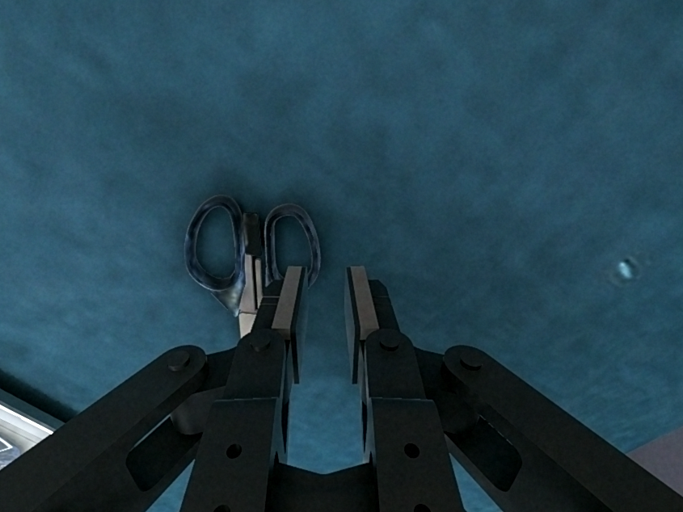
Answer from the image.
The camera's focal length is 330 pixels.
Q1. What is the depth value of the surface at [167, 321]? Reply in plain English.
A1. 18.0cm from the camera.

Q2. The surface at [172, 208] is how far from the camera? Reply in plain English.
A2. 14.9cm, roughly.

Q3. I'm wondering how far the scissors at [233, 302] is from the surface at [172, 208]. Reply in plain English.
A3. approx 5.4cm

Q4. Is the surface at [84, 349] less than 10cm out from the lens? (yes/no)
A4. No.

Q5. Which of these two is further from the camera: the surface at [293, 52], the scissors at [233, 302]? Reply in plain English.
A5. The more distant is the scissors at [233, 302].

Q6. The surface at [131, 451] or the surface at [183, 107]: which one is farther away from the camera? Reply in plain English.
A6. My answer is the surface at [183, 107].

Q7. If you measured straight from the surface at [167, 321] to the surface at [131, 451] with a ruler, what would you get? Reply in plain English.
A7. About 11.7cm, straight-line.

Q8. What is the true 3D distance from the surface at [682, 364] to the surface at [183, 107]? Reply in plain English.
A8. Just about 31.2cm.

